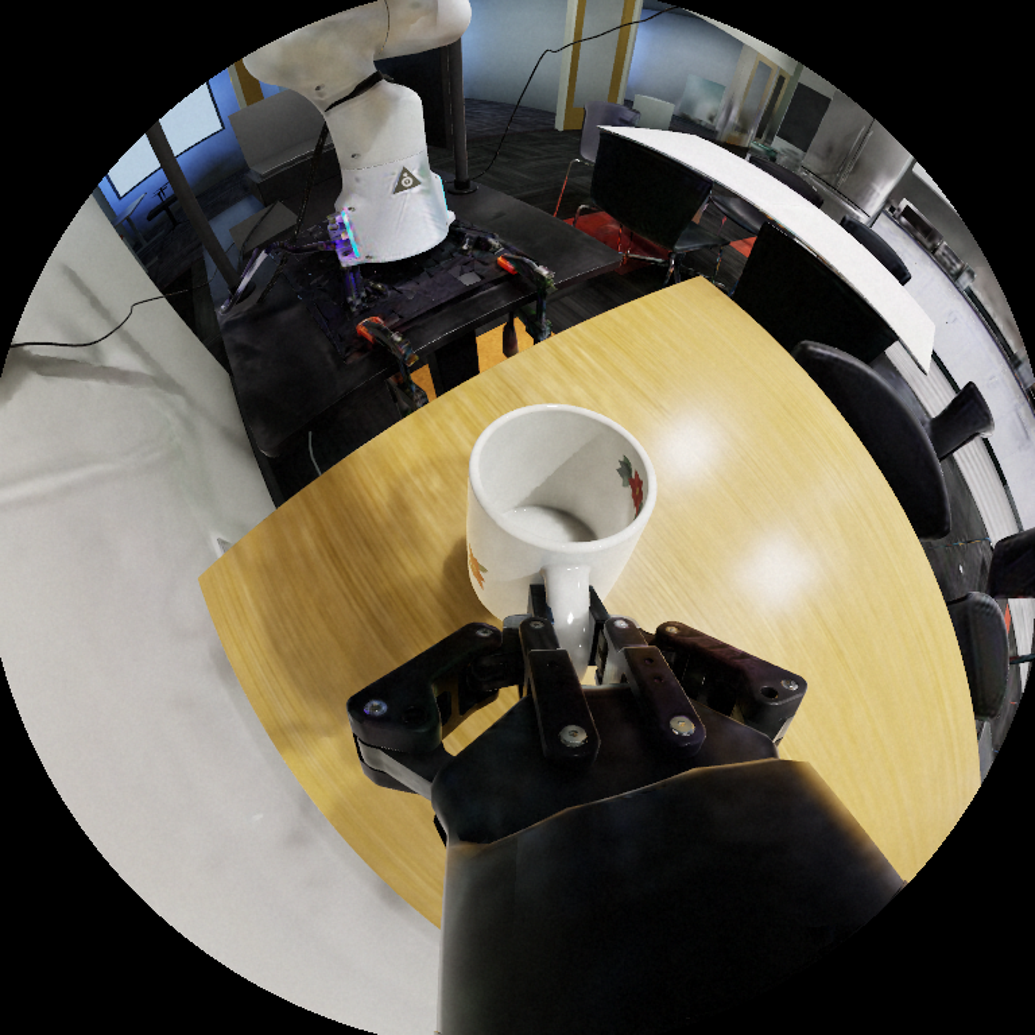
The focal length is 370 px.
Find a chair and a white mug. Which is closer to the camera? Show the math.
Chair: pixel (656, 182), depth ≈ 74.2 cm
White mug: pixel (532, 524), depth ≈ 26.3 cm
Compare the depths: 26.3 < 74.2
Closer: white mug
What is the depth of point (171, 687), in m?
0.264
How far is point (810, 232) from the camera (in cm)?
69.8
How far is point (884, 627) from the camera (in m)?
0.276
